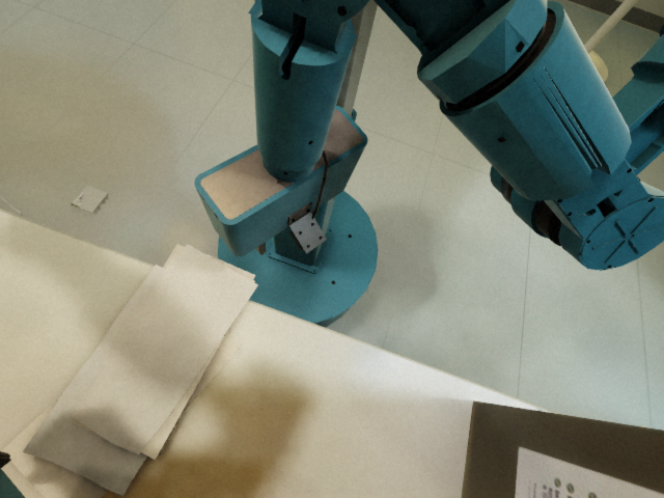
Looking at the white paper towel @ (172, 337) and the surface at (584, 236), the one further back is the white paper towel @ (172, 337).
Measured from the camera, the farther of the surface at (443, 77) and the surface at (288, 279) is the surface at (288, 279).
Comparing the surface at (264, 186) with the surface at (532, 92), the nearer to the camera is the surface at (532, 92).
